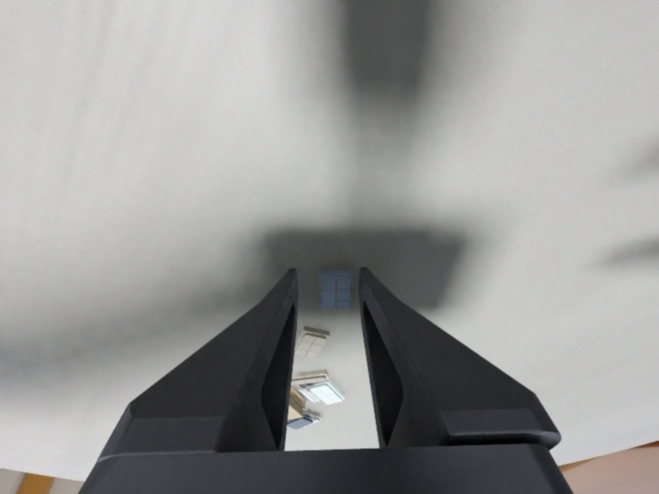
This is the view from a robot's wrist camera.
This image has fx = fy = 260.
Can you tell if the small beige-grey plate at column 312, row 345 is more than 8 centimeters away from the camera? Yep.
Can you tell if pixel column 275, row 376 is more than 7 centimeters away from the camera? Yep.
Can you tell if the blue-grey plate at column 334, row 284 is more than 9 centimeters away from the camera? Yep.
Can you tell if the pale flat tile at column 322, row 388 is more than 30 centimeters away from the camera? Nope.
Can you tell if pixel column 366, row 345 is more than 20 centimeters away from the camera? Nope.
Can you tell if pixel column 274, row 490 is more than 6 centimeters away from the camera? Nope.
